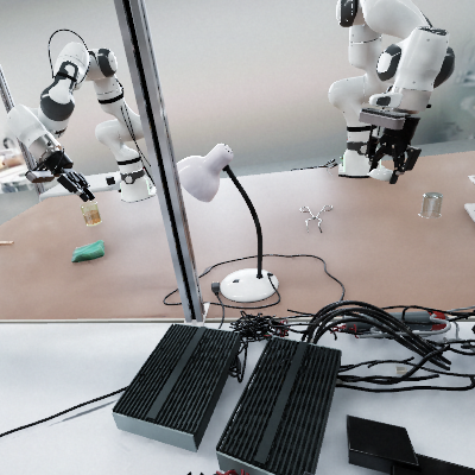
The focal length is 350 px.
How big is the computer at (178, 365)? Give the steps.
Real span ≈ 22.9 cm
Endpoints: (151, 439), (194, 325)
Span in the image = √((194 − 151)² + (439 − 325)²) = 122 px
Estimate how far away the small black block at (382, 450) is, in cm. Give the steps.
Real span ≈ 6.0 cm
Endpoints: (378, 471), (388, 424)
Span in the image = √((388 − 378)² + (471 − 424)²) = 48 px
Distance = focal length × real span / span in the image = 350 × 6.0 / 48 = 43.8 cm
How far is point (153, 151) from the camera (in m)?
0.644
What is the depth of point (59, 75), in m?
1.139
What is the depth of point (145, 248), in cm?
122.3
